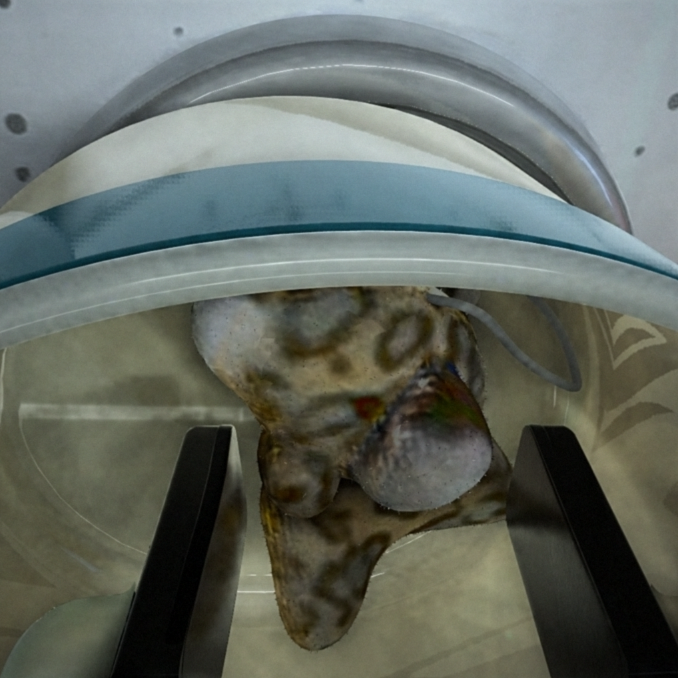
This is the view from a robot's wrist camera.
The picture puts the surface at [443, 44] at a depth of 93 mm.
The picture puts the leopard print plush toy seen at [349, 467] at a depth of 83 mm.
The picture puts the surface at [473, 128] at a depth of 96 mm.
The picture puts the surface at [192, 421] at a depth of 110 mm.
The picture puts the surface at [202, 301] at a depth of 72 mm.
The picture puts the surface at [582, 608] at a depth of 66 mm.
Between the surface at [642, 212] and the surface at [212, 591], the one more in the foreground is the surface at [212, 591].
